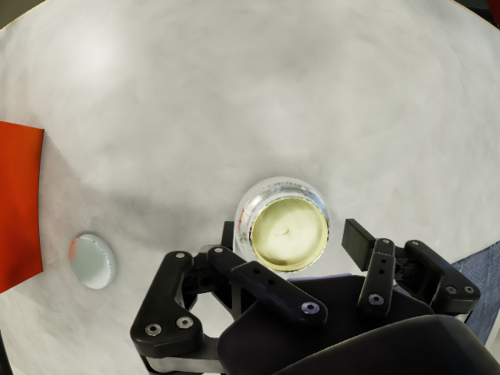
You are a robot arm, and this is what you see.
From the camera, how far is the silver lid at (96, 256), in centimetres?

20.9

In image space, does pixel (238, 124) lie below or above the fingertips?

above

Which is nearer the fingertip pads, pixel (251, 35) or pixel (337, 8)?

pixel (251, 35)

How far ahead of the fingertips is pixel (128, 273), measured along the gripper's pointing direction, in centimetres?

4.1

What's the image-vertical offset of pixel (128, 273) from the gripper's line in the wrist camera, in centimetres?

down: 7.7

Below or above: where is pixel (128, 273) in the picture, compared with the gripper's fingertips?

below

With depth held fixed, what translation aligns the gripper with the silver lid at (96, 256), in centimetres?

left: 19.4, then down: 5.4

